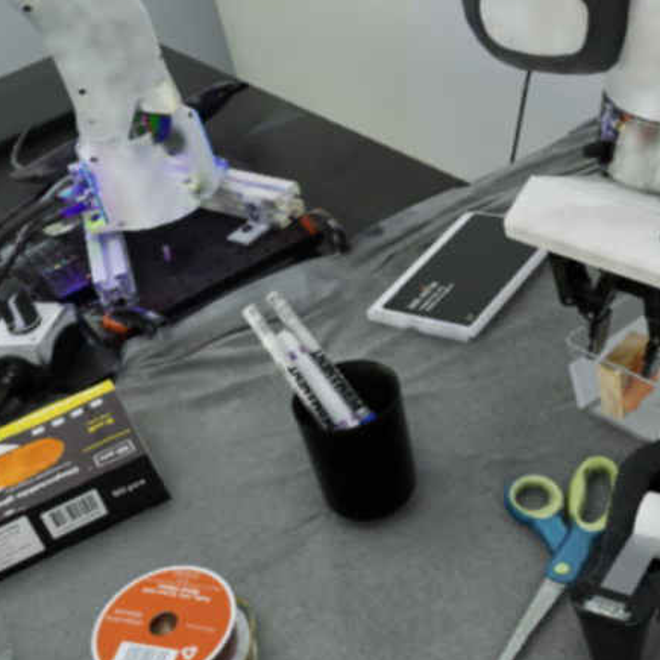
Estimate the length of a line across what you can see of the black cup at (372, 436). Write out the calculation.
Real span ~ 7.8 cm
Opposite edges: (308, 458), (407, 425)
Apparent span = sqrt((407 - 308)**2 + (458 - 425)**2) = 104 px
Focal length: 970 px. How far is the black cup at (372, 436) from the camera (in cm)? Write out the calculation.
Depth = focal length * real span / apparent span = 970 * 7.8 / 104 = 72.8 cm
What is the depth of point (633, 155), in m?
0.589
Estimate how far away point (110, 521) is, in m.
0.834
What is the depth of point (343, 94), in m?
2.252
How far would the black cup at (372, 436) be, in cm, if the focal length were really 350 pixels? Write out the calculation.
Depth = focal length * real span / apparent span = 350 * 7.8 / 104 = 26.2 cm
